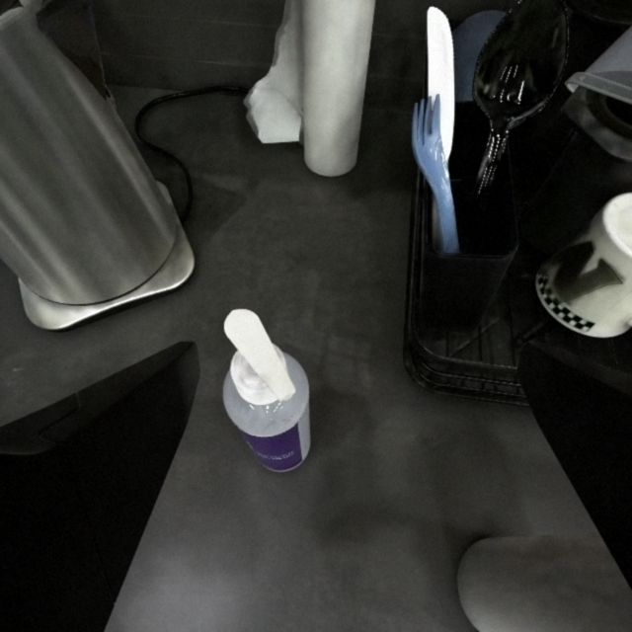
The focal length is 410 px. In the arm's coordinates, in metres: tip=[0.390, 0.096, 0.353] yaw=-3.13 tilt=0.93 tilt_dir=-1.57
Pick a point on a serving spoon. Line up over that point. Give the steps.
Serving spoon: at (517, 70)
Spot straight below the gripper: (328, 481)
Error right in the picture ≈ 0.129 m
Error up in the picture ≈ 0.244 m
Picture right, in the arm's axes = (cos(yaw), sin(yaw)) = (cos(-3.13), sin(-3.13)) = (-1.000, -0.012)
Picture up, in the arm's axes = (-sin(yaw), cos(yaw)) = (0.012, -1.000)
Move = error right × picture right + error up × picture up = 0.129 × (-1.000, -0.012) + 0.244 × (0.012, -1.000) = (-0.126, -0.246) m
Target = tip + move = (0.390, 0.096) + (-0.126, -0.246) = (0.264, -0.150) m
Length of the move = √((-0.126)² + (-0.246)²) = 0.276 m
Already lined up (within 0.02 m)? 0.276 ≥ 0.02, so no
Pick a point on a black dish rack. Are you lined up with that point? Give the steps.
Black dish rack: at (425, 352)
Spot straight below the gripper: (328, 481)
Error right in the picture ≈ 0.057 m
Error up in the picture ≈ 0.060 m
Picture right, in the arm's axes = (cos(yaw), sin(yaw)) = (cos(-3.13), sin(-3.13)) = (-1.000, -0.012)
Picture up, in the arm's axes = (-sin(yaw), cos(yaw)) = (0.012, -1.000)
Move = error right × picture right + error up × picture up = 0.057 × (-1.000, -0.012) + 0.060 × (0.012, -1.000) = (-0.056, -0.061) m
Target = tip + move = (0.390, 0.096) + (-0.056, -0.061) = (0.334, 0.035) m
Length of the move = √((-0.056)² + (-0.061)²) = 0.083 m
Lined up (within 0.02 m)? 0.083 ≥ 0.02, so no
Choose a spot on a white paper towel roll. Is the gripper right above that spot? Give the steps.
White paper towel roll: at (289, 106)
Spot straight below the gripper: (328, 481)
Error right in the picture ≈ -0.040 m
Error up in the picture ≈ 0.378 m
Picture right, in the arm's axes = (cos(yaw), sin(yaw)) = (cos(-3.13), sin(-3.13)) = (-1.000, -0.012)
Picture up, in the arm's axes = (-sin(yaw), cos(yaw)) = (0.012, -1.000)
Move = error right × picture right + error up × picture up = -0.040 × (-1.000, -0.012) + 0.378 × (0.012, -1.000) = (0.045, -0.378) m
Target = tip + move = (0.390, 0.096) + (0.045, -0.378) = (0.435, -0.282) m
Length of the move = √(0.045² + (-0.378)²) = 0.381 m
Lined up (within 0.02 m)? 0.381 ≥ 0.02, so no
